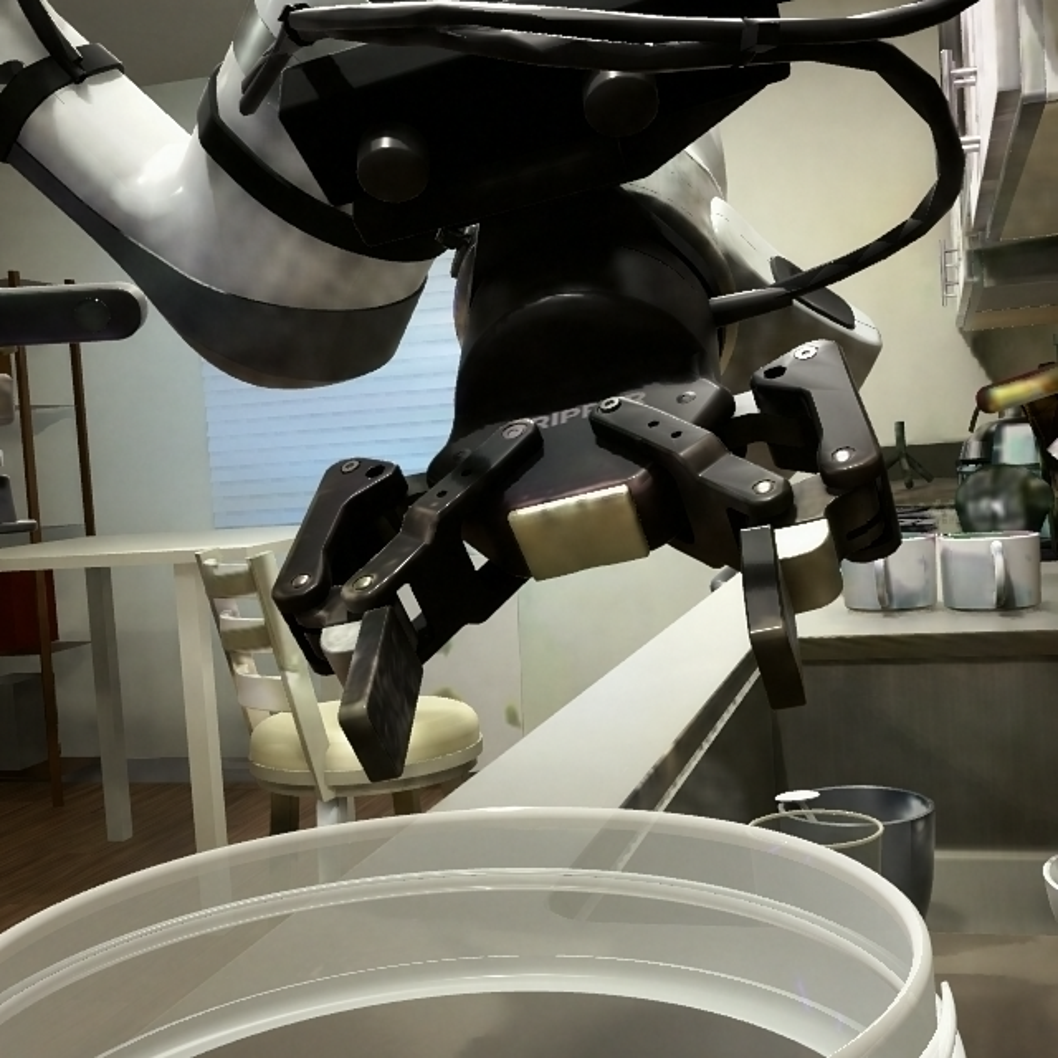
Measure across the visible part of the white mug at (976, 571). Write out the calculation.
Actual size ~ 8.6 cm
Edge pixels: (941, 571), (1041, 571)
Size in pixels = 1041 - 941 = 100 px
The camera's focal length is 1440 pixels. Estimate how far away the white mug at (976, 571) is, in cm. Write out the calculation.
Distance from the camera = focal length * actual size / size in pixels = 1440 * 8.6 / 100 = 123.8 cm
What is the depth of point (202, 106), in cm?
48.9
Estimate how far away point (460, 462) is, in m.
0.376
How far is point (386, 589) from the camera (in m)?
0.339
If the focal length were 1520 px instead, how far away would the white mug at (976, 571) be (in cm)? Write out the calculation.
Distance from the camera = focal length * actual size / size in pixels = 1520 * 8.6 / 100 = 130.7 cm
